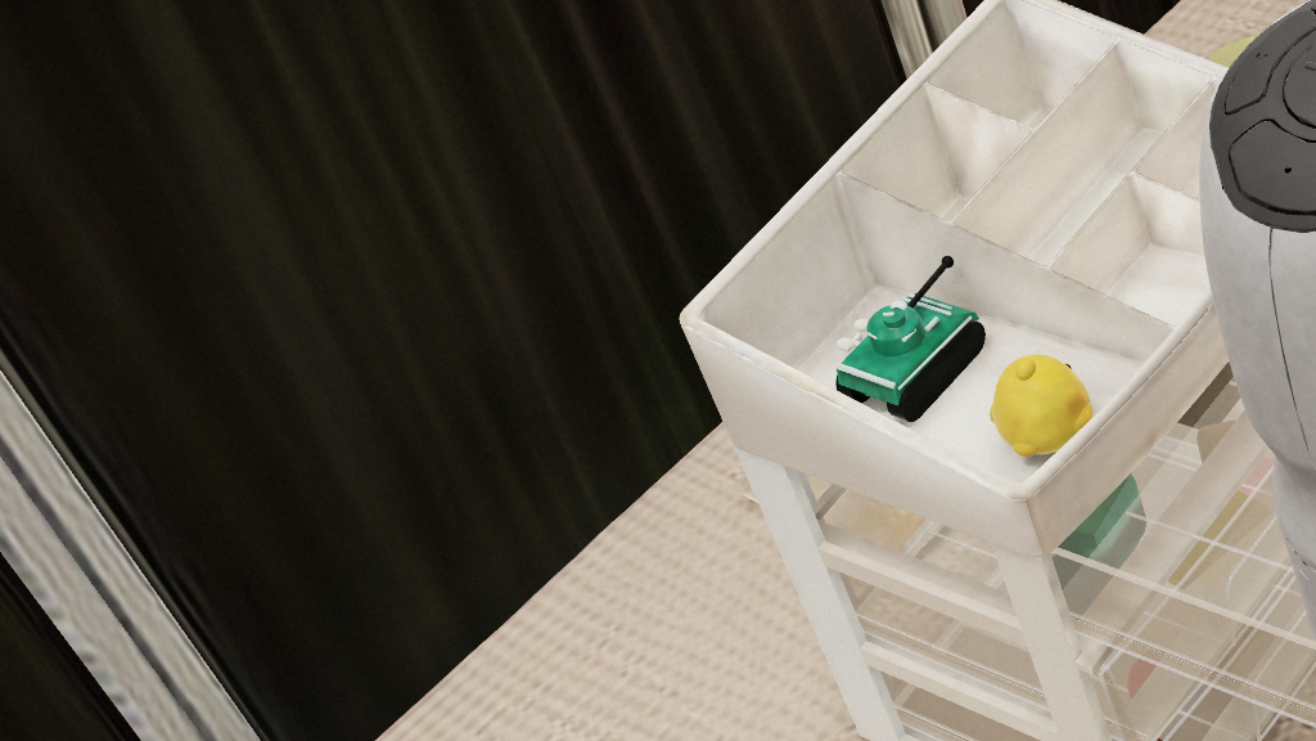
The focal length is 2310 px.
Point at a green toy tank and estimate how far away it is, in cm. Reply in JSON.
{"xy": [931, 332], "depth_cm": 84.5}
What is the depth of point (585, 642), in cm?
108.9
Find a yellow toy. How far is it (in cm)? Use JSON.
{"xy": [1036, 382], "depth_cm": 79.4}
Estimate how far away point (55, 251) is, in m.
1.05
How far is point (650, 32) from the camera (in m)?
1.12
